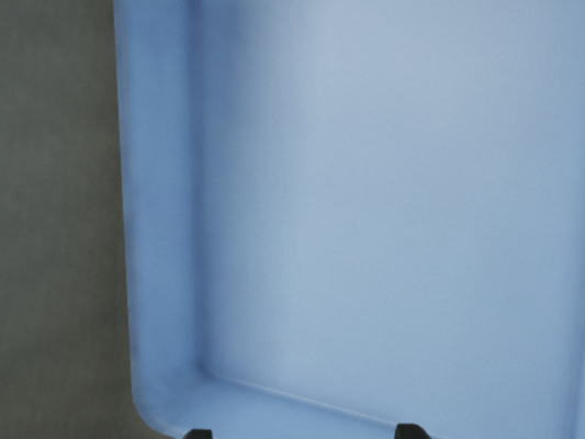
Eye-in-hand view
Hey, which is nearer the camera, pixel [26, 69] or pixel [85, 352]?
A) pixel [26, 69]
B) pixel [85, 352]
A)
What is the depth value of pixel [389, 221]?
A) 2045 mm
B) 325 mm
C) 600 mm
D) 1108 mm
B)
If I'm looking through this camera, how far away is pixel [155, 100]?
A) 340 mm
B) 678 mm
C) 2695 mm
D) 1352 mm
A)
How far into the scene is pixel [329, 398], counting from the camera?
A) 359 mm
B) 675 mm
A)
What's the 3D distance pixel [389, 221] to pixel [329, 398]?
A) 86 mm
B) 153 mm
C) 270 mm
A)
How far away does pixel [228, 111] sit from the point where this was shot?
A) 173 mm
B) 346 mm
B)
Estimate the real-world distance between pixel [26, 69] and pixel [155, 100].
A) 14 mm
B) 22 mm
C) 51 mm
D) 33 mm
C)
What is the depth value of pixel [31, 364]?
A) 803 mm
B) 370 mm
B)
